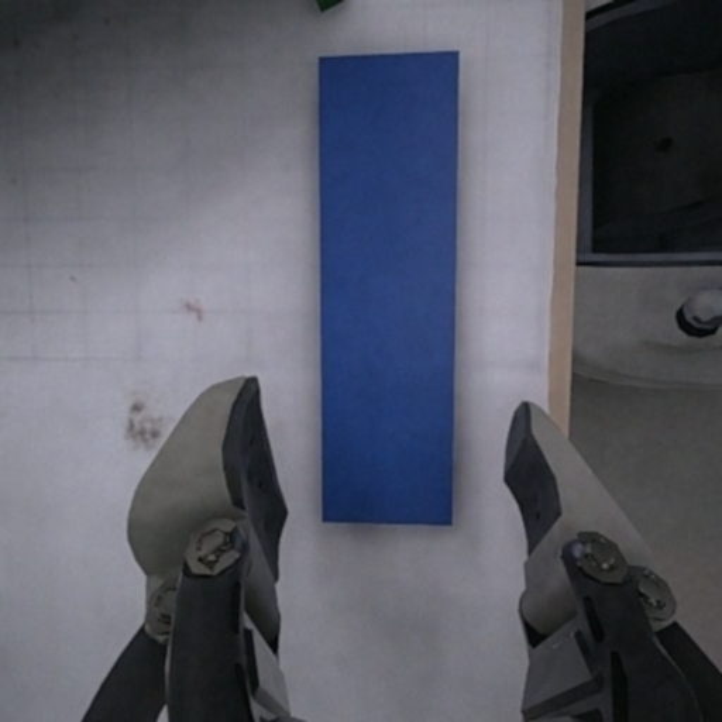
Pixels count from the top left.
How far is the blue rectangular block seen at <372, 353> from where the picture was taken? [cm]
~13.7 centimetres.
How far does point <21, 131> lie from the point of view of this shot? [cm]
~15.4 centimetres.
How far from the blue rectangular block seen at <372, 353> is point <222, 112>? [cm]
~11.5 centimetres.
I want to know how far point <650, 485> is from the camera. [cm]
~78.2 centimetres.
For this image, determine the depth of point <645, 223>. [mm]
~561 millimetres.
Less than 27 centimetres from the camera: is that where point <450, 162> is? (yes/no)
Yes.
